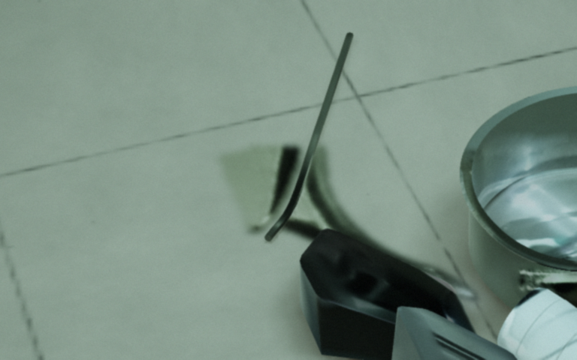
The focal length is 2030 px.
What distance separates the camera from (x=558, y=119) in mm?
1980

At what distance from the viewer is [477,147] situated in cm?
190.4

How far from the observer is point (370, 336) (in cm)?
181.0

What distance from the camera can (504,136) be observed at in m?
1.953

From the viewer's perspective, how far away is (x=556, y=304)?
1760mm

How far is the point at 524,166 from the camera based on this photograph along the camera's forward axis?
199.9 centimetres

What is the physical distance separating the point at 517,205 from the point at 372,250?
0.569 feet

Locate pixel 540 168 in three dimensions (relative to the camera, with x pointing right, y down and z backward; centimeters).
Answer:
(25.0, -1.2, -201.0)

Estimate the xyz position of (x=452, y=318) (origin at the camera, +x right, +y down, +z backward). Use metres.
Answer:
(0.148, 0.125, -1.828)

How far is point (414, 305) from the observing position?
1827mm

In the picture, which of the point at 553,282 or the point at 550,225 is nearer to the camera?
the point at 553,282

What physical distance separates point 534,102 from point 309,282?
0.307m

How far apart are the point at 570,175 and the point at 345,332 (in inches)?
13.18

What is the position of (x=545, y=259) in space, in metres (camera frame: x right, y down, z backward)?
(0.226, 0.070, -1.779)

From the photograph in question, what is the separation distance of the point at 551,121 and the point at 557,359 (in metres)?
0.322

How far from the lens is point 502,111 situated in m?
1.944

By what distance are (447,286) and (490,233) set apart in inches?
3.49

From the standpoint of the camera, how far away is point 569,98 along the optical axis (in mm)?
1968

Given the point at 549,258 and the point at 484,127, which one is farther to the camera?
the point at 484,127

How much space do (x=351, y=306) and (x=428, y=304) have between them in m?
0.081
